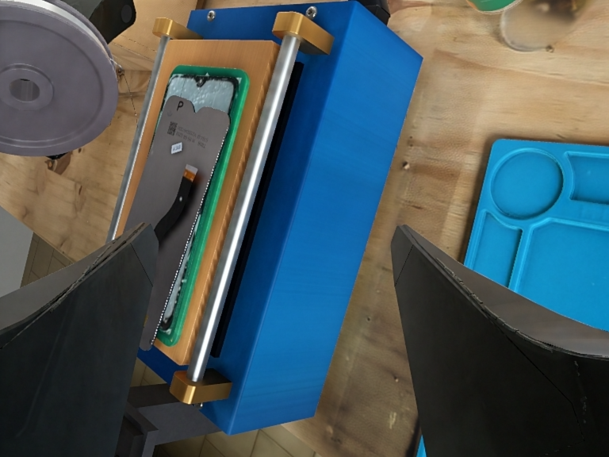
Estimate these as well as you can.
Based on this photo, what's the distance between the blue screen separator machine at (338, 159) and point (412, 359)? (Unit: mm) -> I get 190 millimeters.
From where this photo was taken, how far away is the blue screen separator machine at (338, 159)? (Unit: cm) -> It's 30.6 centimeters away.
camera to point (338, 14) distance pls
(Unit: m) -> It's roughly 0.289 meters from the lens.
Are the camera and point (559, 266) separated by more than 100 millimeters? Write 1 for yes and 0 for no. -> 1
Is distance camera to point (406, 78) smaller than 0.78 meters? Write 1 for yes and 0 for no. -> 1
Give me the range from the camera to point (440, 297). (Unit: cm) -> About 11.0 centimeters.
